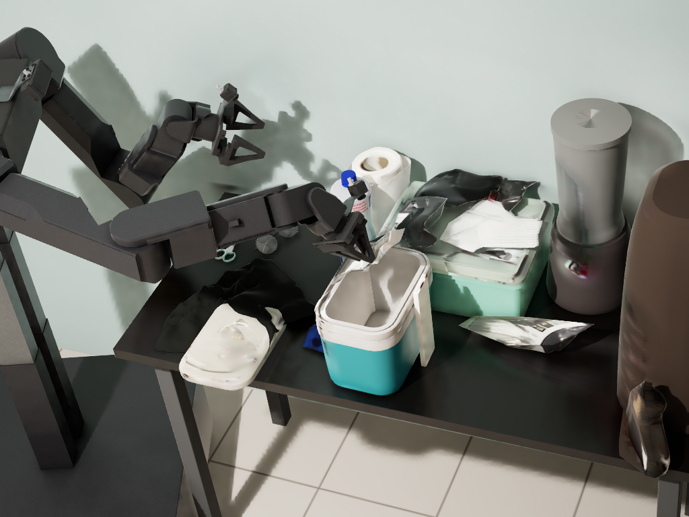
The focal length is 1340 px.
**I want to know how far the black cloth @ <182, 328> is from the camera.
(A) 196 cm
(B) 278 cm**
B

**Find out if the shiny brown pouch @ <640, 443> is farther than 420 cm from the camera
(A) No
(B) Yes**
A

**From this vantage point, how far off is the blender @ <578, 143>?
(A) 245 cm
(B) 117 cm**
A

